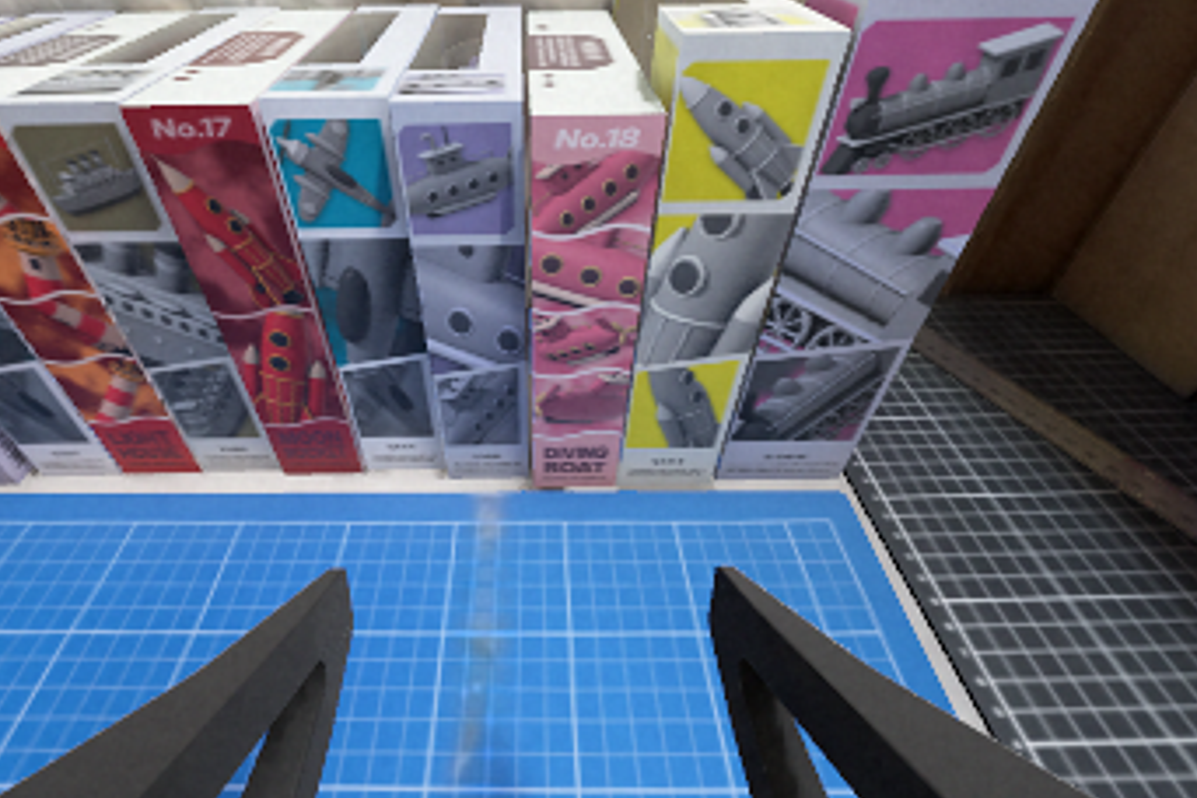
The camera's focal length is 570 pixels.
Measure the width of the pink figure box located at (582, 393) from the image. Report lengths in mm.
Around 40 mm.
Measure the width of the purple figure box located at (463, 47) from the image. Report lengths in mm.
Around 39 mm.
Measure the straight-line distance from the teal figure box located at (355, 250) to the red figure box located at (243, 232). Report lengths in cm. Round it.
Around 4 cm.
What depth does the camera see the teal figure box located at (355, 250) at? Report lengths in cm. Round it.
Around 21 cm.
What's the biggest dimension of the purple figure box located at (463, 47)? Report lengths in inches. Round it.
Around 9 in.
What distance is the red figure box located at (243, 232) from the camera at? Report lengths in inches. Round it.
Around 8 in.
